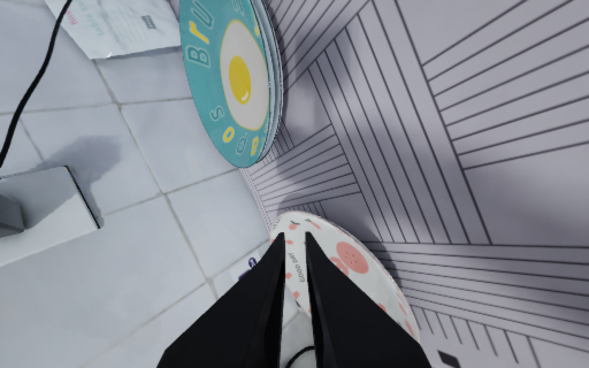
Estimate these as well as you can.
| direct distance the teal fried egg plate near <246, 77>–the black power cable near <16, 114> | 0.191 meters |
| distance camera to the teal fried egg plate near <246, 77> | 0.209 meters |
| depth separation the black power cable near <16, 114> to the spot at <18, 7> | 0.092 meters |
